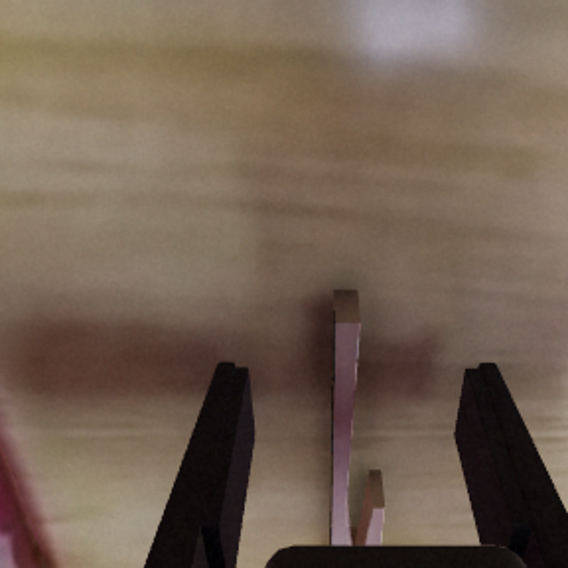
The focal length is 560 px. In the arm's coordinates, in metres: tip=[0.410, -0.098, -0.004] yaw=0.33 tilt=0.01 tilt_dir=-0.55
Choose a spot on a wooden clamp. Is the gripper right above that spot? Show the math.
Wooden clamp: at (344, 308)
Going straight down, the gripper lands at: (355, 392)
Gap right in the picture ≈ -0.002 m
Gap up in the picture ≈ 0.021 m
Picture right, in the arm's axes = (cos(yaw), sin(yaw)) = (cos(0.33), sin(0.33)) = (0.946, 0.324)
Picture up, in the arm's axes = (-sin(yaw), cos(yaw)) = (-0.324, 0.946)
Move = gap right × picture right + gap up × picture up = -0.002 × (0.946, 0.324) + 0.021 × (-0.324, 0.946) = (-0.009, 0.019) m
New position = tip + move = (0.410, -0.098) + (-0.009, 0.019) = (0.401, -0.079) m
Length of the move = √((-0.009)² + 0.019²) = 0.021 m
Lined up (within 0.02 m)? 0.021 ≥ 0.02, so no
